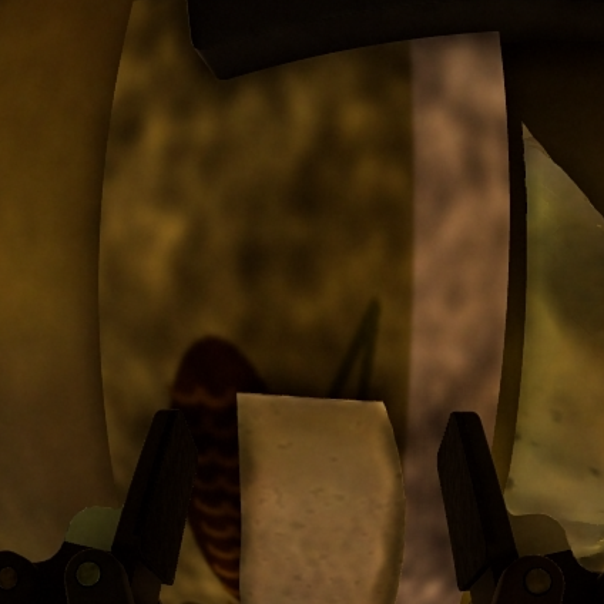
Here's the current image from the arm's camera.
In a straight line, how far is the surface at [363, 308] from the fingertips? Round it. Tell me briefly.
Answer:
The surface at [363, 308] is 3 cm away.
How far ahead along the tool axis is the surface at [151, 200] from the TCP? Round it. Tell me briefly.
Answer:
That'd be 3 cm.
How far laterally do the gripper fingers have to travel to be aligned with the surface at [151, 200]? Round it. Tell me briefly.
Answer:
About 4 cm to the left.
